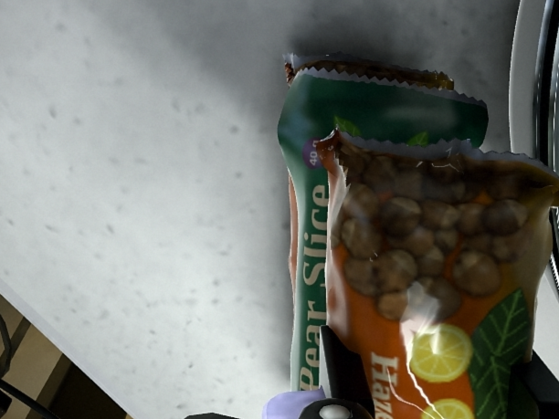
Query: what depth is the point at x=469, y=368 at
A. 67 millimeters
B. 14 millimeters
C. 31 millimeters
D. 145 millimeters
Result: D.
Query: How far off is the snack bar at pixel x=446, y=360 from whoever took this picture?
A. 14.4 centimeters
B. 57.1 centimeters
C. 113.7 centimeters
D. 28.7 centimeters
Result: A.
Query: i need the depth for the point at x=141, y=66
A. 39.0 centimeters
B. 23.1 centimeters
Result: B.
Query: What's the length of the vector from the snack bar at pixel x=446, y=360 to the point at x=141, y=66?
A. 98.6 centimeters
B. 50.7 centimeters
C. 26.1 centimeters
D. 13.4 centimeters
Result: D.
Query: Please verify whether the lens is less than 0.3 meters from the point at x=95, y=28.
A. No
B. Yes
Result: B.
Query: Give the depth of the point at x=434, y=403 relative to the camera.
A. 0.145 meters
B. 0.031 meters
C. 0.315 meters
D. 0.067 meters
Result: A.
